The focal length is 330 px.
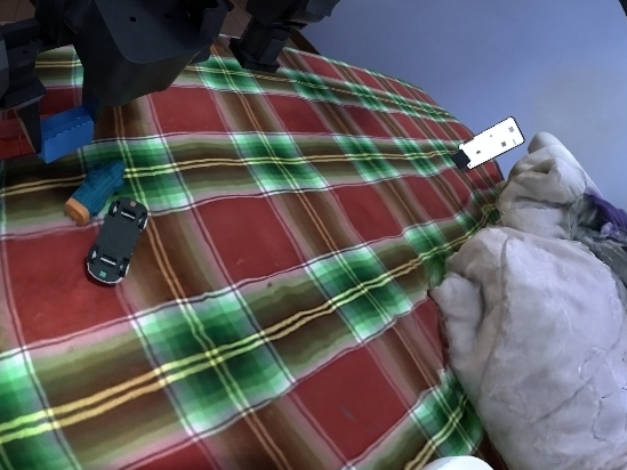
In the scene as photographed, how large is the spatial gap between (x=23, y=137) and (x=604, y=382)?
20.16 inches

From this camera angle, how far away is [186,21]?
0.411 ft

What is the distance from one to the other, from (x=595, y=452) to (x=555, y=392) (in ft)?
0.23

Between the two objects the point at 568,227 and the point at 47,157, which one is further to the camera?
the point at 568,227

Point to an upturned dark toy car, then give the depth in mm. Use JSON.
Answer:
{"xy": [112, 264], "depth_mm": 182}

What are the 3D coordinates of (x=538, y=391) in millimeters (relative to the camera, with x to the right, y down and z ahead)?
(186, 140, 214)

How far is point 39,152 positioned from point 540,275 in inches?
16.49

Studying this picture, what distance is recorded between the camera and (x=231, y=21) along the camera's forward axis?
5.377 feet

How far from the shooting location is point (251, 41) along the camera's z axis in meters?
0.39

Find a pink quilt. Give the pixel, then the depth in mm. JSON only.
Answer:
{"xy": [544, 326], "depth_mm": 234}

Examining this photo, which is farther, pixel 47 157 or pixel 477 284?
pixel 477 284

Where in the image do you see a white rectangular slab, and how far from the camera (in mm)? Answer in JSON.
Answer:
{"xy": [489, 143], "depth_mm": 599}

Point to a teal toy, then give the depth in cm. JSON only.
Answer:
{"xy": [78, 207], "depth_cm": 17.9}

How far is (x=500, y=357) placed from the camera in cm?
24.9

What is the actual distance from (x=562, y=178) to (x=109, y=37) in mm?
514

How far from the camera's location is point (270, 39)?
38.3cm

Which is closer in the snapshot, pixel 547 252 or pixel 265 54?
pixel 547 252

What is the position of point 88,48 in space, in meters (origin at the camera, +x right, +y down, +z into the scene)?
(-0.098, -0.075, 0.101)

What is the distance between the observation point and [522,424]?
0.21m

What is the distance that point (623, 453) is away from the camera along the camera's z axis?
143 millimetres

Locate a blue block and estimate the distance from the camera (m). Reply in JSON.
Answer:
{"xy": [61, 140], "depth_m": 0.173}

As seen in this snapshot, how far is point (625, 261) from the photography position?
249mm
